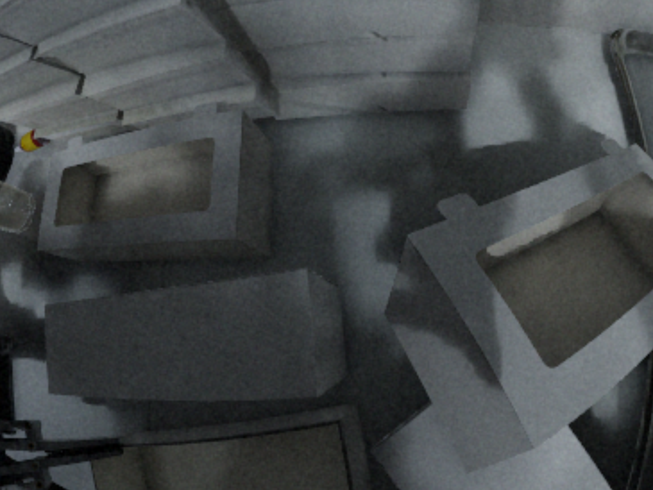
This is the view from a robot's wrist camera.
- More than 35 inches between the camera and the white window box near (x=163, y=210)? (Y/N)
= N
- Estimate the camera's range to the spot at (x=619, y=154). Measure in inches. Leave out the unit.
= 10.7
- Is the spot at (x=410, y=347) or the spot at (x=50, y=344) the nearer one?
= spot at (x=410, y=347)
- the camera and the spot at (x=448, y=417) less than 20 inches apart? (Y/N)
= Y
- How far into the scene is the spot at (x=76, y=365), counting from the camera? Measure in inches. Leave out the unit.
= 11.6
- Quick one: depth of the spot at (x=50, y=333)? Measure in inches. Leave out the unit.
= 12.1
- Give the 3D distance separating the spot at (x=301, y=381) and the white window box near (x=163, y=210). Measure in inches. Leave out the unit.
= 8.1
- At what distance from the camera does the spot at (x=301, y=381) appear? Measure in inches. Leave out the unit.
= 10.1
